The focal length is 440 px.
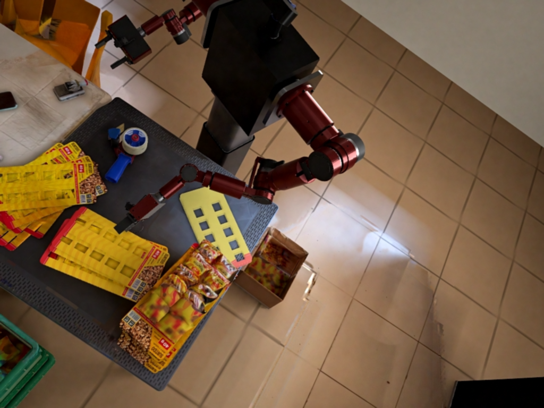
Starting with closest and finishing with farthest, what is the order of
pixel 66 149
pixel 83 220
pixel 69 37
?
pixel 83 220 → pixel 66 149 → pixel 69 37

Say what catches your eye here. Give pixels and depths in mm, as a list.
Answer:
- green plastic crate (6,385): 1328 mm
- yellow card (142,275): 1439 mm
- filled display card (196,277): 1369 mm
- tape dispenser (120,144): 1687 mm
- fanned yellow cards (88,193): 1566 mm

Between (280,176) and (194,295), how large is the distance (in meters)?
0.457

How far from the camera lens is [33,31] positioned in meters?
2.018

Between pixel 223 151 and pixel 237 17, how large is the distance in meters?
0.572

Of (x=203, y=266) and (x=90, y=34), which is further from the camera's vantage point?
(x=90, y=34)

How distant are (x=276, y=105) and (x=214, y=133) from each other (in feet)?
1.585

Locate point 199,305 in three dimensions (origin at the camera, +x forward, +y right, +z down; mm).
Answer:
(1326, -217, 304)

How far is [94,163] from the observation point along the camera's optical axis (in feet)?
5.334

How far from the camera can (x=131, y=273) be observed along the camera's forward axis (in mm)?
1440

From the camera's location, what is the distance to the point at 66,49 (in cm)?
202.3

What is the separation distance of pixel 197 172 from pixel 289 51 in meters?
0.492

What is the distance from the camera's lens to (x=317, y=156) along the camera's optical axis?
4.288 feet

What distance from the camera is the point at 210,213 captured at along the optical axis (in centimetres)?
168.9

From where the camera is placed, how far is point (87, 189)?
157.0cm

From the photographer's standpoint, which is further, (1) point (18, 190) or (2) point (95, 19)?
(2) point (95, 19)

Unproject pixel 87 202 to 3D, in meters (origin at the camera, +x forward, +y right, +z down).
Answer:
(1.554, -0.645, -0.007)

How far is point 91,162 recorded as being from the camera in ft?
5.294
